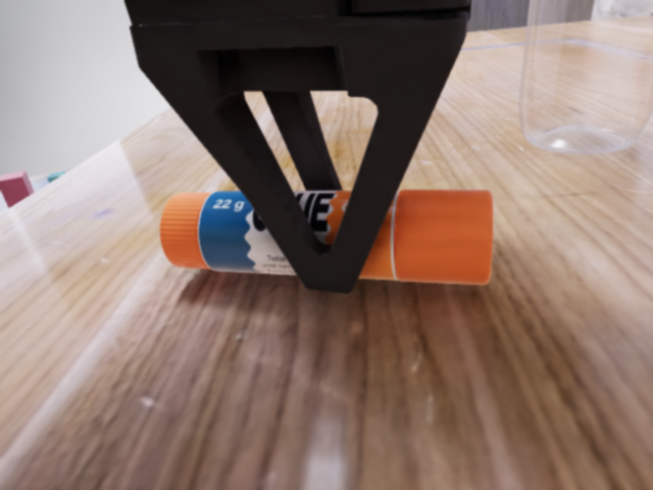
Question: What's the length of the vector from pixel (45, 268) to pixel (372, 192), in inches?
Answer: around 5.7 inches

Question: From the camera's point of view, is pixel (604, 376) more than 1.8 inches away?
Answer: yes

Question: Of pixel (511, 481) and pixel (45, 268), which one is farther from the camera?
Answer: pixel (45, 268)

Question: distance from camera to pixel (160, 49), in inches?
Answer: around 3.7 inches

